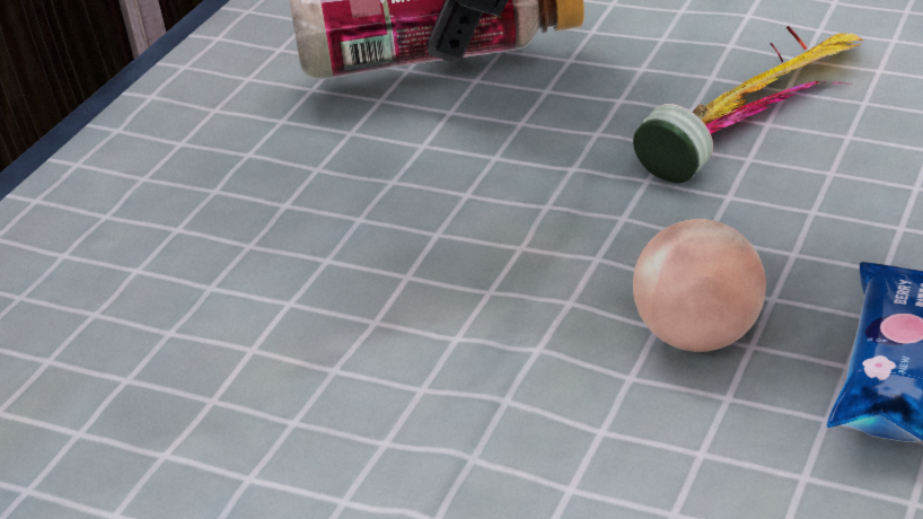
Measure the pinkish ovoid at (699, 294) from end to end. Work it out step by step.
Physical span ≈ 6.2 cm
Endpoints: (699, 218), (699, 351)
Span in pixels = 351 - 218 = 133 px
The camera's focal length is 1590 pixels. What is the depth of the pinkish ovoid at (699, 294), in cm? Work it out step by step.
Distance from the camera = focal length · physical span / span in pixels = 1590 · 6.2 / 133 = 74.1 cm
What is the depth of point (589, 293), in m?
0.792
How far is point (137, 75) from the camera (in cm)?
101.5
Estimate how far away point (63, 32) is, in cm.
155.9
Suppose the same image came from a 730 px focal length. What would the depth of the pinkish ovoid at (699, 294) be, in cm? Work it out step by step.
Distance from the camera = focal length · physical span / span in pixels = 730 · 6.2 / 133 = 34.0 cm
